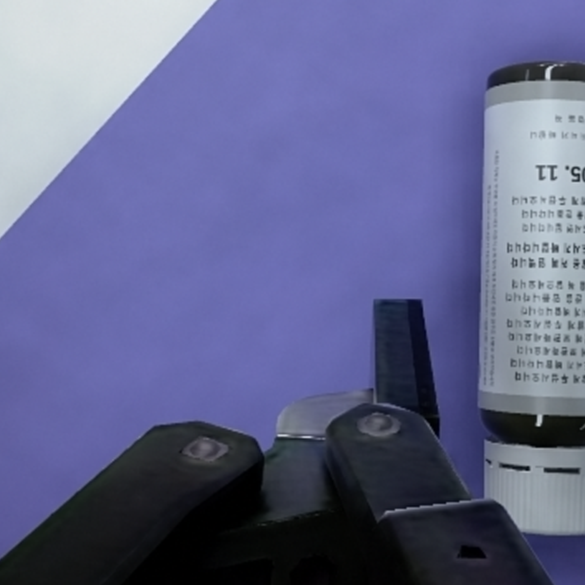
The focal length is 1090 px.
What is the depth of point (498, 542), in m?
0.093
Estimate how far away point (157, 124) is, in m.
0.206
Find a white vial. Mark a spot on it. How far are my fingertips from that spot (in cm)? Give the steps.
Where the fingertips would meet: pixel (539, 363), depth ~ 16.9 cm
White vial: pixel (527, 362), depth ~ 17.9 cm
Forward = object depth - fingertip depth = 17.9 - 16.9 = 1.0 cm
Right of the fingertips ~ -0.1 cm
Down from the fingertips ~ 0.2 cm
Straight-line distance = sqrt(forward**2 + right**2 + down**2) = sqrt(1.0**2 + (-0.1)**2 + 0.2**2) = 1.0 cm
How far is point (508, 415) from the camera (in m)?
0.180
